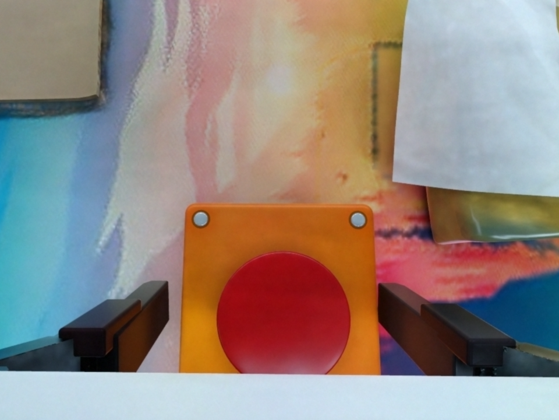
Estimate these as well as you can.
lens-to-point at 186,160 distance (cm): 19
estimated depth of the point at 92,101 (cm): 20
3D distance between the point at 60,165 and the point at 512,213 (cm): 23
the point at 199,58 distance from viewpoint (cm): 20
